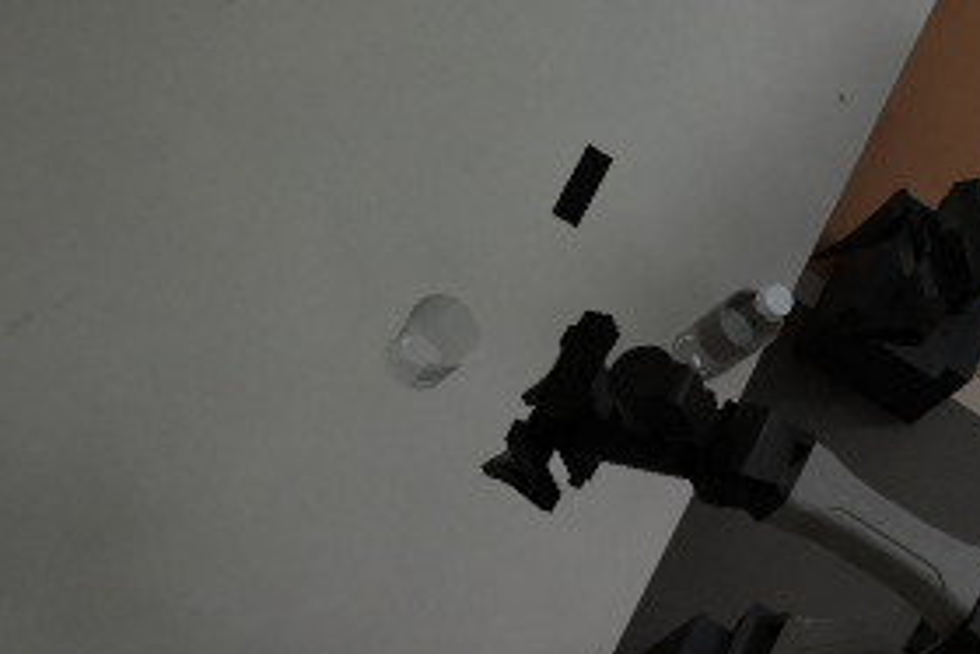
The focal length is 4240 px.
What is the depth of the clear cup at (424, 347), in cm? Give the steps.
Physical span ≈ 8.8 cm
Edge pixels: (395, 377), (465, 307)
Apparent span = √((465 − 395)² + (377 − 307)²) = 99 px
Distance from the camera = focal length × physical span / apparent span = 4240 × 8.8 / 99 = 376.9 cm
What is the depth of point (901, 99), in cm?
428.2
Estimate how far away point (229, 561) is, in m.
3.69
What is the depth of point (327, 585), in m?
3.72
